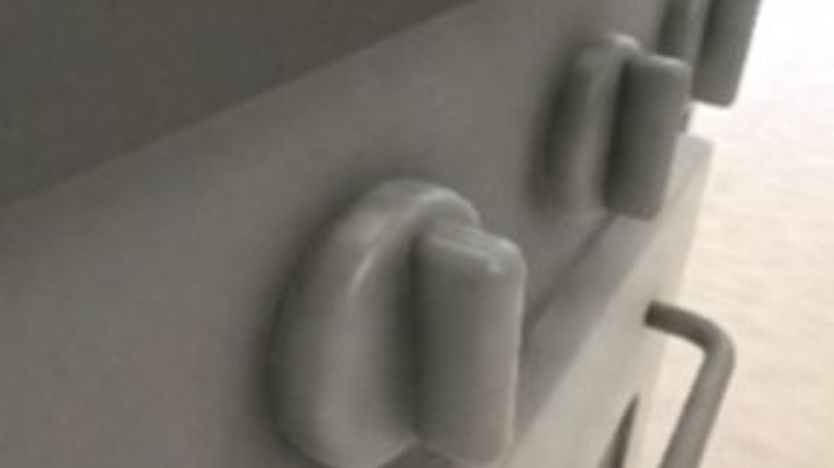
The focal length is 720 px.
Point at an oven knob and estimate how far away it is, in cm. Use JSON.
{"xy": [376, 344], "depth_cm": 7.8}
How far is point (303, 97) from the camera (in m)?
0.069
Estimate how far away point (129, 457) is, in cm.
6.3
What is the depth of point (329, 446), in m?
0.078
